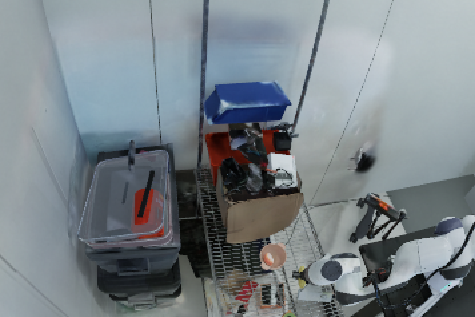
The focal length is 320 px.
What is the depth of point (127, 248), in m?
1.293
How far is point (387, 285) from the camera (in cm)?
89.6
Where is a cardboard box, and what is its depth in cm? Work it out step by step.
Pixel: (266, 220)
Edge pixels: (219, 203), (290, 223)
Apparent size = sqrt((290 - 219)^2 + (223 - 203)^2) = 74 px
Real size: about 36.2 cm
Depth = focal length * real size / apparent size = 320 * 36.2 / 74 = 156.5 cm
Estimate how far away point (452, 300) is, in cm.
121.5
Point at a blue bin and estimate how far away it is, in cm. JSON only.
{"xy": [263, 104], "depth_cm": 134.1}
